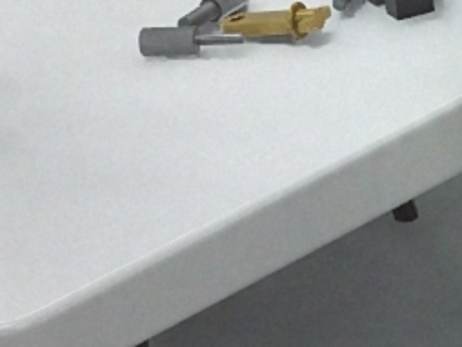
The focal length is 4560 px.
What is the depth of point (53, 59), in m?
2.436
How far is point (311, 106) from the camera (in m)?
2.326
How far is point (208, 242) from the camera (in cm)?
218.4
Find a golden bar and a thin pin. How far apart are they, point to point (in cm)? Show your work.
Golden bar: pixel (257, 22), depth ~ 242.2 cm
Thin pin: pixel (159, 48), depth ~ 241.5 cm
Gap in the image plane ~ 5.3 cm
Depth gap = 242.2 - 241.5 = 0.7 cm
Straight-line distance = sqrt(gap in the image plane**2 + depth gap**2) = sqrt(5.3**2 + 0.7**2) = 5.3 cm
